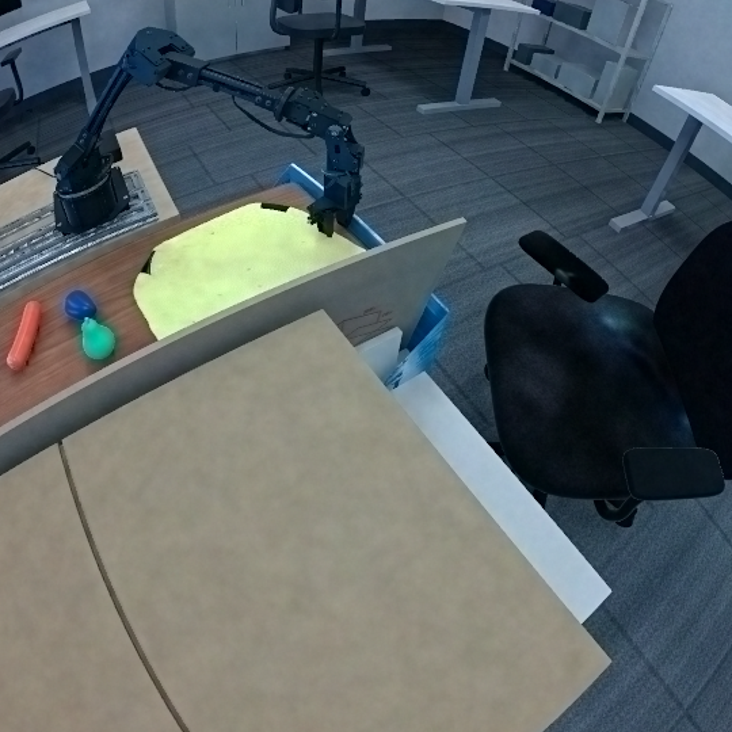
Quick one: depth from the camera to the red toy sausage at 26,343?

19.7 inches.

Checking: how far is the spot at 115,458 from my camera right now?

12.0 inches.

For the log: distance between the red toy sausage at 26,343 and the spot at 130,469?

14.1 inches.

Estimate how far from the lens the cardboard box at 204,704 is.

8.5 inches.

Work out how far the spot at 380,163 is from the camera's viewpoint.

79.6 inches.

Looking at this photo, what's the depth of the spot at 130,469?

11.9 inches.

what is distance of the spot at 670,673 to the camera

32.4 inches.

